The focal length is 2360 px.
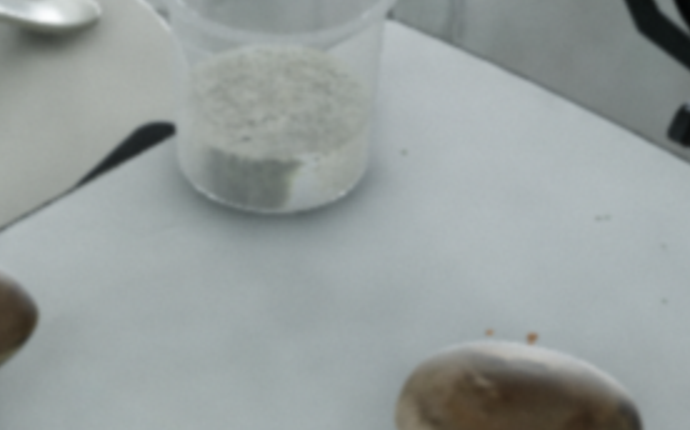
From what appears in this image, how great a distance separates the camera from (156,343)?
25.58 inches

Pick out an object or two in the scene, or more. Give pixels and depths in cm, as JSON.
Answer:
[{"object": "plastic cup", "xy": [308, 111], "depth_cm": 67.4}]

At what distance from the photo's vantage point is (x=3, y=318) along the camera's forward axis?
57.8 cm

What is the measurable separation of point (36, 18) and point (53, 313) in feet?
0.655

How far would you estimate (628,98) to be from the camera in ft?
6.648

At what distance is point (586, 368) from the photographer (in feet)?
1.978

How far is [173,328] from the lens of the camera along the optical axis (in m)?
0.655

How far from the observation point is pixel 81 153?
788 millimetres

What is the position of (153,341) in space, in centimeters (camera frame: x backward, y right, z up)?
(-65.1, -5.3, -3.5)

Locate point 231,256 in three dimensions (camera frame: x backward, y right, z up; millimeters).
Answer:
(-681, -33, -12)

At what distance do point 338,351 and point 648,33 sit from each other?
0.797 feet

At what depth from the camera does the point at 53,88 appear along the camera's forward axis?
0.817 metres

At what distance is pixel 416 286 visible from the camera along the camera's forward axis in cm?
67.4
